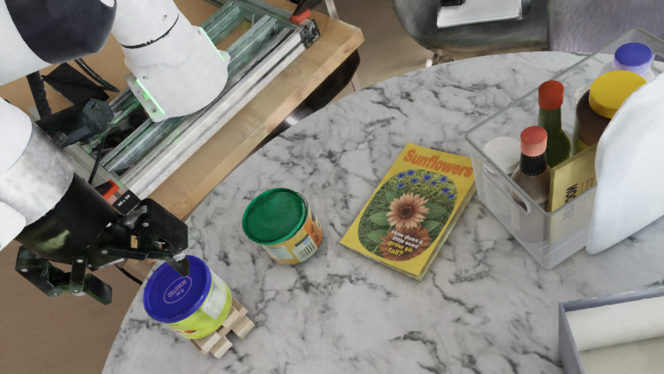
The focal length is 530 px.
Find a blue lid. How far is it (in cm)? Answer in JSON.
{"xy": [189, 291], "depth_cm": 61.5}
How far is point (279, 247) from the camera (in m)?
0.688
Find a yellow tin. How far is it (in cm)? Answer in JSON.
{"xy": [207, 314], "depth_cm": 62.2}
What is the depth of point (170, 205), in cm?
89.2
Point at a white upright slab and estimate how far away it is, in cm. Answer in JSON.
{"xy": [645, 149], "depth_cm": 50.5}
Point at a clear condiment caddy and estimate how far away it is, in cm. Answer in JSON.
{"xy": [571, 223], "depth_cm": 56.3}
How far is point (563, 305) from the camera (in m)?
0.480
